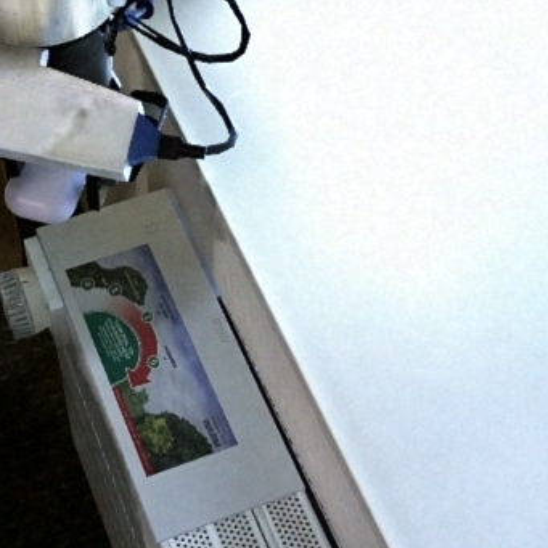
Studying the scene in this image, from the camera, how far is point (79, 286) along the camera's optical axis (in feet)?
3.29

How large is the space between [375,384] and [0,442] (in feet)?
2.93

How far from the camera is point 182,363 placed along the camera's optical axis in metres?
0.97

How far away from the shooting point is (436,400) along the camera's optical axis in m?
0.78

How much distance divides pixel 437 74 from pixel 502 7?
0.09m

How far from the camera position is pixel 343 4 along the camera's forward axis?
966 millimetres

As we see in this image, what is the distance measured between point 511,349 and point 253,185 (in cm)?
21.0

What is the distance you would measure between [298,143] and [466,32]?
174 millimetres

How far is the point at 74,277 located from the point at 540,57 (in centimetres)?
41.1

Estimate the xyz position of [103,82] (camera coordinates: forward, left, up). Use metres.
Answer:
(0.661, 0.094, 0.106)

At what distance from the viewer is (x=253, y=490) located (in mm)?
918

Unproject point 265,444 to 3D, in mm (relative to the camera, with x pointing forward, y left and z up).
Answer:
(939, 7, -131)

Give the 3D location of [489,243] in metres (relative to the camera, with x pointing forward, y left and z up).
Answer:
(0.851, -0.147, 0.021)

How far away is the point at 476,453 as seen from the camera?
2.515 feet

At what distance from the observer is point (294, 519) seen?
0.91 meters

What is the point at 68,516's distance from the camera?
151.3 cm

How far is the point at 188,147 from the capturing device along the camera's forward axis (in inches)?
22.98
